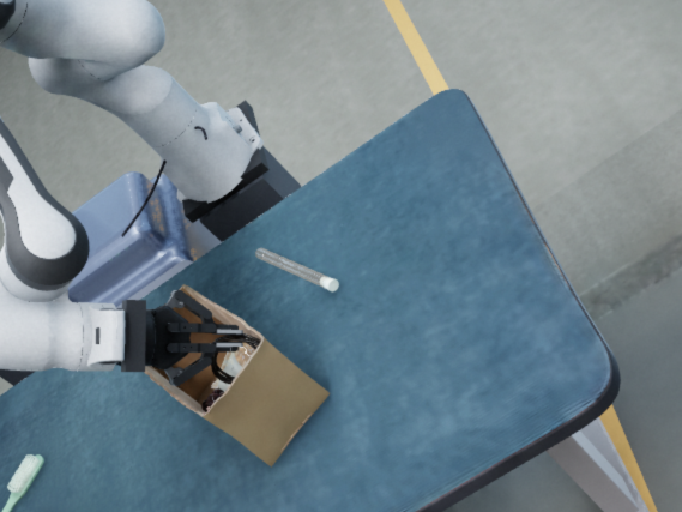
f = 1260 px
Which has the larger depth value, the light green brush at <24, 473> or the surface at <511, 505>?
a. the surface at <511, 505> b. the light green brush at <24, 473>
a.
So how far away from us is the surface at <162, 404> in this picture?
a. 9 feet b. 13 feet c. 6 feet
c.
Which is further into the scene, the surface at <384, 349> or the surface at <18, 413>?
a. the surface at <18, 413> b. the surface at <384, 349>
a.
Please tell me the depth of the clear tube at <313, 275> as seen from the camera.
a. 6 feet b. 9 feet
a.
